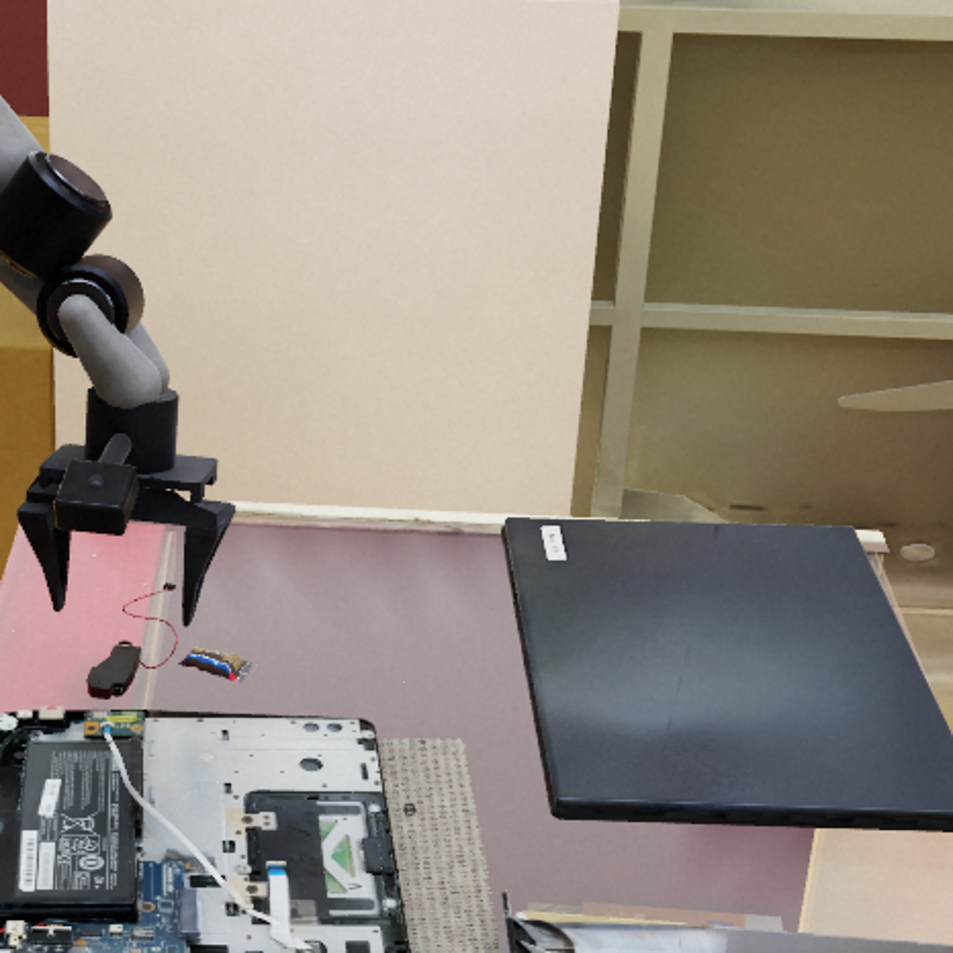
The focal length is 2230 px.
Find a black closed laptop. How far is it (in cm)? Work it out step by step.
Location: (653, 684)
Opposite edges: (525, 669), (926, 679)
Size in pixels = √((926 - 525)² + (679 - 669)²) = 401 px
True size ≈ 24.7 cm
Depth = focal length · true size / size in pixels = 2230 · 24.7 / 401 = 137.4 cm
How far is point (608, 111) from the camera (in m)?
2.528
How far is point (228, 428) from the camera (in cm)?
275.1
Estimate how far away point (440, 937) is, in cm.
120.3
